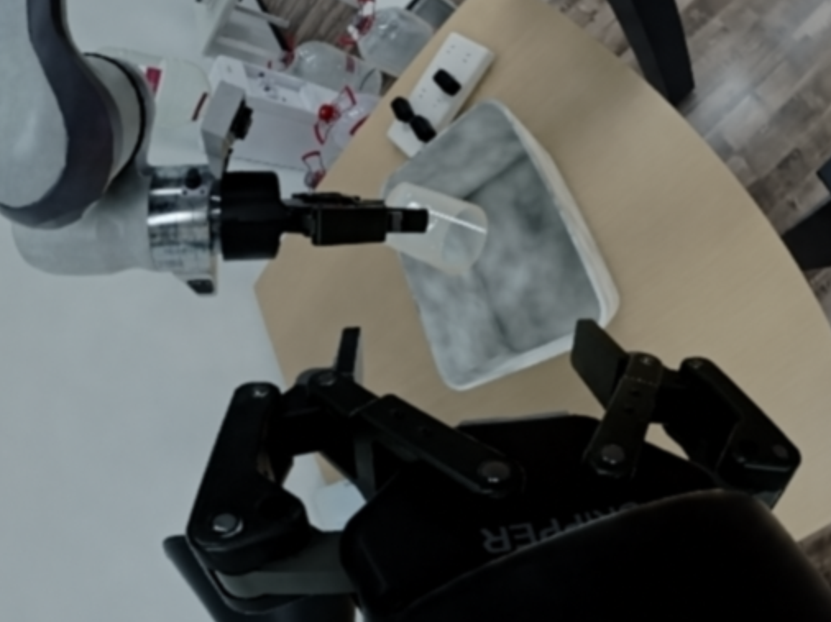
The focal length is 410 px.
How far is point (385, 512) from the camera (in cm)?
6.8
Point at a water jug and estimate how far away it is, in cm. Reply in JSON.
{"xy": [406, 38], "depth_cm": 124.2}
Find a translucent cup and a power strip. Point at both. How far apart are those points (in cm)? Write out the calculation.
Translucent cup: at (445, 251), depth ≈ 36.2 cm
Power strip: at (440, 82), depth ≈ 58.9 cm
Difference in the image plane ≈ 29.9 cm
Depth difference = 58.9 - 36.2 = 22.7 cm
Straight-line distance = sqrt(difference in the image plane^2 + depth difference^2) = sqrt(29.9^2 + 22.7^2) = 37.5 cm
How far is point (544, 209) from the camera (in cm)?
54.1
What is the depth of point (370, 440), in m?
0.09
